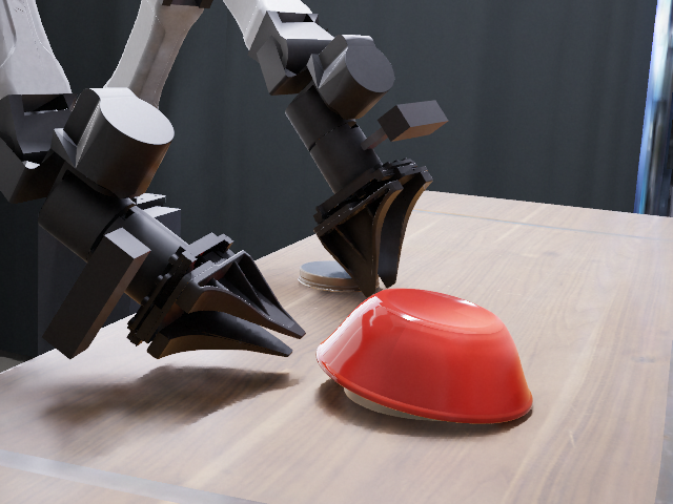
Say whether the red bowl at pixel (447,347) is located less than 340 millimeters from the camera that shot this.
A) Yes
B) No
B) No
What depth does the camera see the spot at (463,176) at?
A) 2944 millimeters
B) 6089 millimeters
A) 2944 millimeters
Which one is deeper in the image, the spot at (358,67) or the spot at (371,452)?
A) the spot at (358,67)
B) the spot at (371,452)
A) the spot at (358,67)
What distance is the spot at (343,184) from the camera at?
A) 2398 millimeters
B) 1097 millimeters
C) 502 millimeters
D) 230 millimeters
B) 1097 millimeters
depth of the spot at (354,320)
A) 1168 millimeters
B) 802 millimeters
B) 802 millimeters
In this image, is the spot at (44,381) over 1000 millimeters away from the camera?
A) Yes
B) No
B) No
